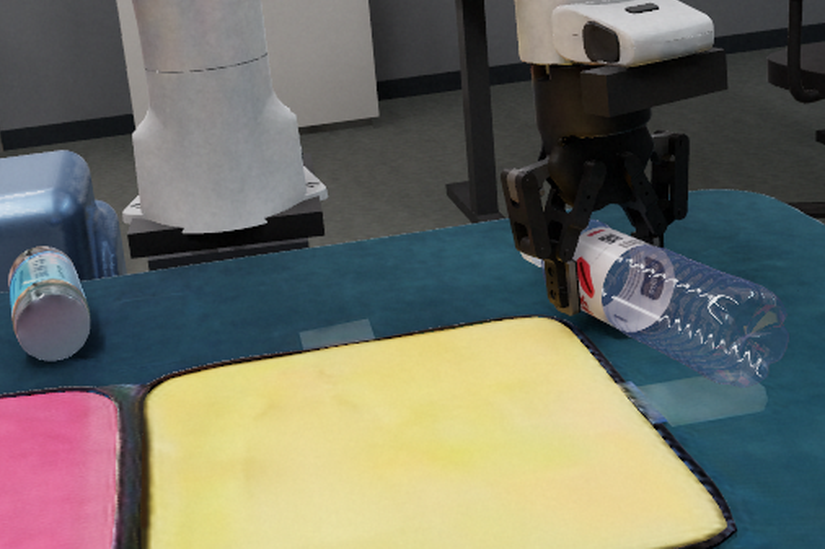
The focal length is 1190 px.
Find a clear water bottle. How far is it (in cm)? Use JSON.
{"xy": [666, 308], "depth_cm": 71.0}
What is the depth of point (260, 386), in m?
0.758
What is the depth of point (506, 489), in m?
0.615
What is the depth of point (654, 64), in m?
0.703
